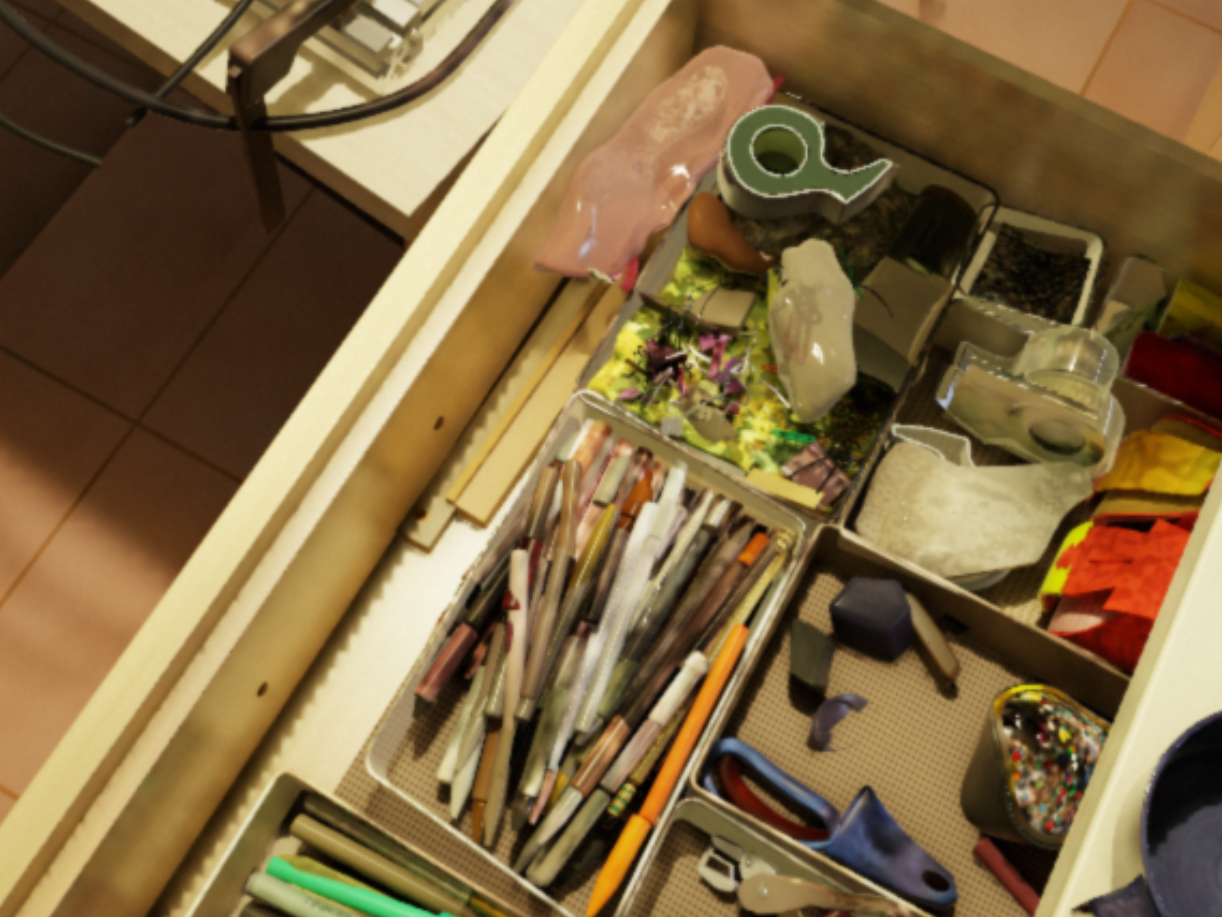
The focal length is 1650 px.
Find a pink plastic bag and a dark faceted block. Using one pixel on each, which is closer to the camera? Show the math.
Pink plastic bag: at (707, 95), depth ≈ 92.9 cm
Dark faceted block: at (885, 632), depth ≈ 83.7 cm
Compare the depths: 83.7 < 92.9
Closer: dark faceted block
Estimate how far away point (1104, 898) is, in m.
0.577
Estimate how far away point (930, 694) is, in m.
0.850
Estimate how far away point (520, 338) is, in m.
0.927
